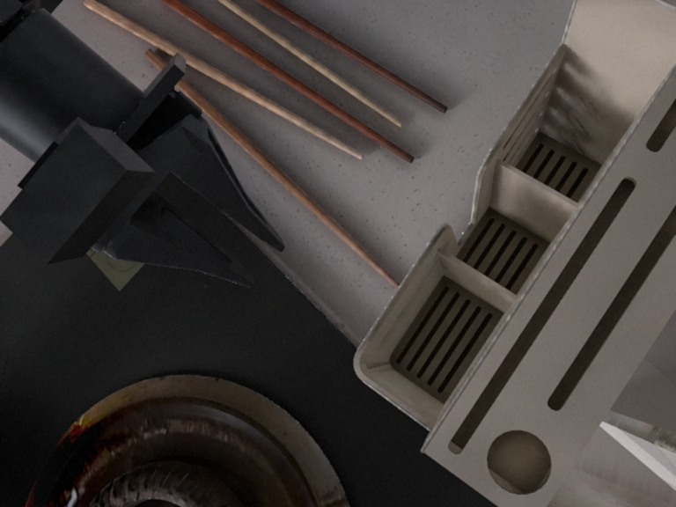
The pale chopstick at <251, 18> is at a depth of 431 millimetres.
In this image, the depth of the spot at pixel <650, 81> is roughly 242 millimetres.
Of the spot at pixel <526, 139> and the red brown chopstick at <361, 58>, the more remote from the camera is the red brown chopstick at <361, 58>.
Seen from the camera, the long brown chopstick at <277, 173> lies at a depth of 405 millimetres.
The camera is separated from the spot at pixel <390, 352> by 342 millimetres.
